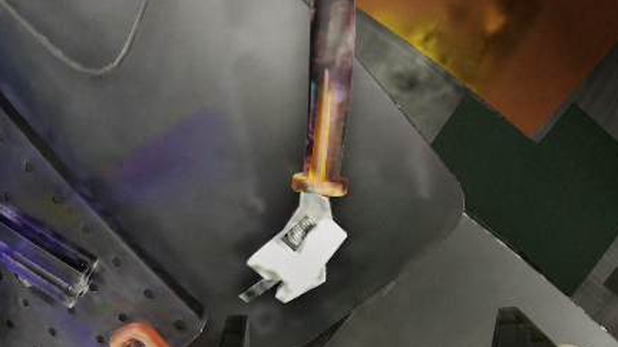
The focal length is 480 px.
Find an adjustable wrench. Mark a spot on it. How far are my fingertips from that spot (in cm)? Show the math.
Where the fingertips would meet: pixel (370, 322), depth: about 16.6 cm
Adjustable wrench: pixel (321, 155), depth: about 22.5 cm
Forward = object depth - fingertip depth = 22.5 - 16.6 = 5.9 cm
Right of the fingertips: about -1.0 cm
Down from the fingertips: about -6.7 cm
Straight-line distance = sqrt(forward^2 + right^2 + down^2) = sqrt(5.9^2 + (-1.0)^2 + (-6.7)^2) = 9.0 cm
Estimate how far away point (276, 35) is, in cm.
22.8
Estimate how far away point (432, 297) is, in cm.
27.1
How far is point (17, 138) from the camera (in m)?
0.250
